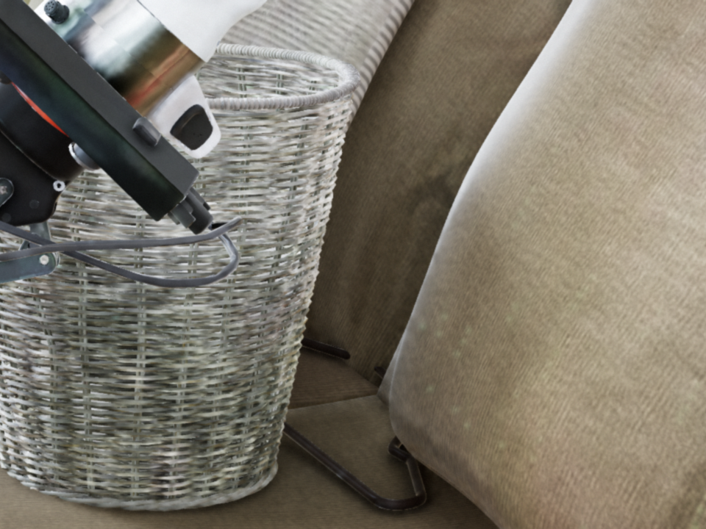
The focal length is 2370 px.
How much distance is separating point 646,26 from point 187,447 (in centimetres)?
39.7

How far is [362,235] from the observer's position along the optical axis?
6.019 feet

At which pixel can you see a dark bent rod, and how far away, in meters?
[307, 444], 1.643 meters

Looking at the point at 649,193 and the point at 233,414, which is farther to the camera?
the point at 233,414

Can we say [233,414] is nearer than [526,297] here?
No

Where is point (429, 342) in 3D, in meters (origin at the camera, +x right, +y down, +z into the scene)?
(0.049, 0.050, 1.522)

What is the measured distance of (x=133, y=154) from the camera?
1219 mm

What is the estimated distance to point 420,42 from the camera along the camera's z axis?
185.2cm

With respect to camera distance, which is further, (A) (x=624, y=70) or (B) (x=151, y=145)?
(A) (x=624, y=70)

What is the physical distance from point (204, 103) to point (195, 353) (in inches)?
8.94

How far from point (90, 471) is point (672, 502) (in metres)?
0.412

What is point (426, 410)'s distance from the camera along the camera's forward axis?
150.9 centimetres

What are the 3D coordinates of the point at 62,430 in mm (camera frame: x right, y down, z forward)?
(-187, 107, 1526)

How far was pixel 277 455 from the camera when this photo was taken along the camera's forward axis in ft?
5.432

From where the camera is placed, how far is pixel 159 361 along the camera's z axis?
149.8 cm

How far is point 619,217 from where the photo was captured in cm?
139.2

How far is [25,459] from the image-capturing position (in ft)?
5.119

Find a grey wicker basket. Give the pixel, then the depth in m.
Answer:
(141, 463), 1.601 m

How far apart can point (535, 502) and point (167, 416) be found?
26.9cm
